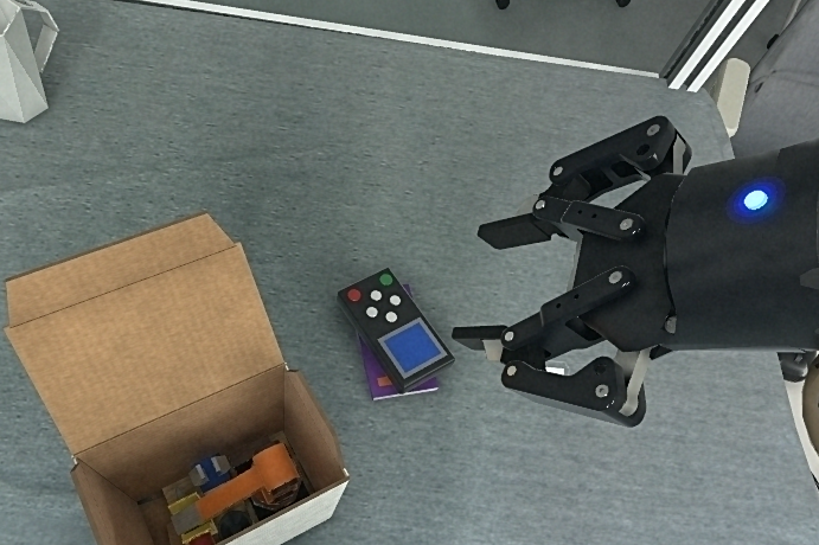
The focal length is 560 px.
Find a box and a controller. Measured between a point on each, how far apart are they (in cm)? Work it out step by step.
Box: at (117, 351), depth ≈ 31.5 cm
Controller: at (404, 334), depth ≈ 51.1 cm
Gap in the image plane ≈ 18.3 cm
Depth gap = 51.1 - 31.5 = 19.6 cm
Total distance = √(gap in the image plane² + depth gap²) = √(18.3² + 19.6²) = 26.8 cm
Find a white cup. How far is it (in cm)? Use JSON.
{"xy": [13, 76], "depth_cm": 55.6}
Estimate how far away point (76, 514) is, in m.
0.444
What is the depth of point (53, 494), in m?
0.449
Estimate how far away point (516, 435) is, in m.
0.509
